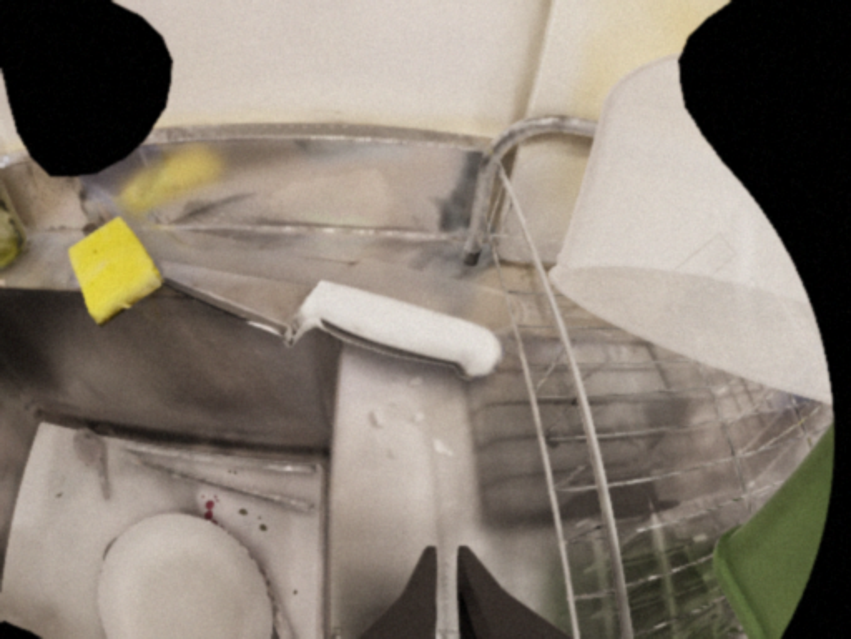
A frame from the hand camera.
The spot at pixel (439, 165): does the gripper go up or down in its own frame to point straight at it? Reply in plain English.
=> Move the gripper up.
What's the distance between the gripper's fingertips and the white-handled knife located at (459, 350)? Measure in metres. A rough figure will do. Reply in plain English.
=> Looks like 0.16 m.
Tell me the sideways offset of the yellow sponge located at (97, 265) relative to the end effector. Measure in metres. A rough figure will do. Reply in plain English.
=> I'd say 0.28 m to the left.
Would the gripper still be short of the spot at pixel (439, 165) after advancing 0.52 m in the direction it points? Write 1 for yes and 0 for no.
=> 0
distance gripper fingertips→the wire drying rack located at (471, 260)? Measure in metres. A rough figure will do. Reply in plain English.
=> 0.27 m.
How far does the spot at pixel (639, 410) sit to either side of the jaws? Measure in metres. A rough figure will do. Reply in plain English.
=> 0.16 m to the right, roughly.
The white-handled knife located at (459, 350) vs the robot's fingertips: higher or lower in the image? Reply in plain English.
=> In the image, the white-handled knife located at (459, 350) appears higher than the robot's fingertips.
